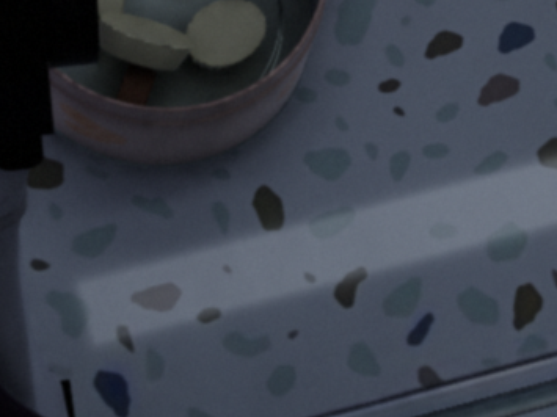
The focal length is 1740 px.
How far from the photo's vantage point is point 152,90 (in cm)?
74.1

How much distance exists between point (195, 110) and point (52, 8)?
0.338 metres

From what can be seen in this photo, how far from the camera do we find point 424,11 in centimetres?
77.2

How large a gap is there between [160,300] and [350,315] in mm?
79

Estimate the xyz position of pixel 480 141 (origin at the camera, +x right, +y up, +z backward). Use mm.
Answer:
(87, 29, -757)

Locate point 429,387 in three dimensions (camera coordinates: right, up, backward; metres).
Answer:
(0.061, -0.074, -0.727)

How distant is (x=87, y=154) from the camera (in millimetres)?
736

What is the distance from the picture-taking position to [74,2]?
0.341m

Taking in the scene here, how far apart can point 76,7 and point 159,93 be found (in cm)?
40.0

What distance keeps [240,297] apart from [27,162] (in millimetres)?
352

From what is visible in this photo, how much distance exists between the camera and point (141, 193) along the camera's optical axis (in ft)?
2.407

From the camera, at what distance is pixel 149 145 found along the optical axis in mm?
711

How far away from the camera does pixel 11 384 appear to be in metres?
0.455

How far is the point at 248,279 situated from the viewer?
28.65 inches
